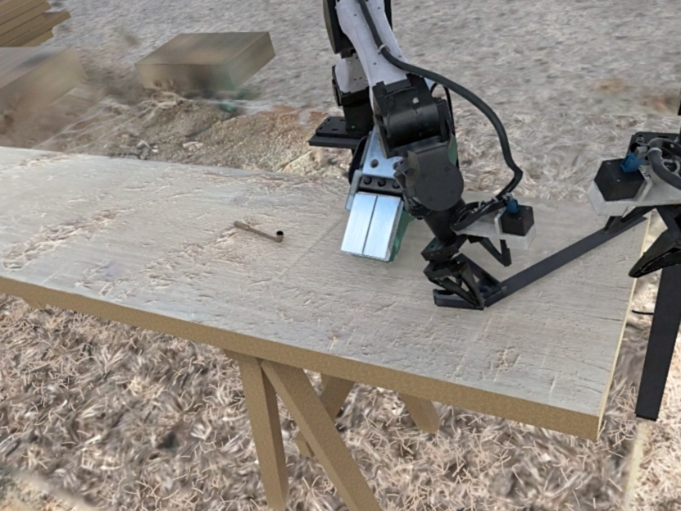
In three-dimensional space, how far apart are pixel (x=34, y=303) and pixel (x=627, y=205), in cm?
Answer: 211.3 cm
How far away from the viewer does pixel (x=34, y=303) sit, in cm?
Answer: 216.3 cm
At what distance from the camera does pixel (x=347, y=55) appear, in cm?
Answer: 95.2 cm
